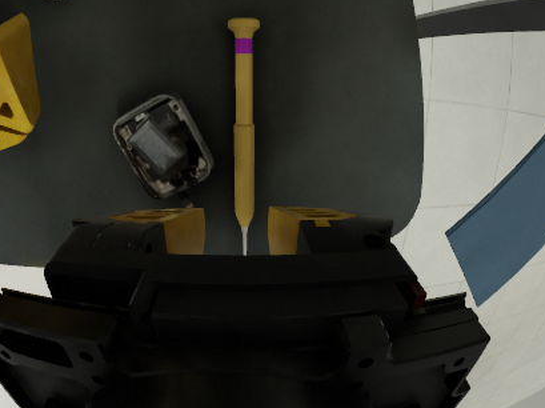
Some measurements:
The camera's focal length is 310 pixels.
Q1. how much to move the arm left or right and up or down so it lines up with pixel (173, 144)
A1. Left 2.9 cm, up 3.3 cm

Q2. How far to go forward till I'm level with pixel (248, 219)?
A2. 1.8 cm

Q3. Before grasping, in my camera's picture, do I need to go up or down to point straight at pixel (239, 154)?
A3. Up

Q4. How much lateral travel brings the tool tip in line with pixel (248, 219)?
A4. Right 0.5 cm

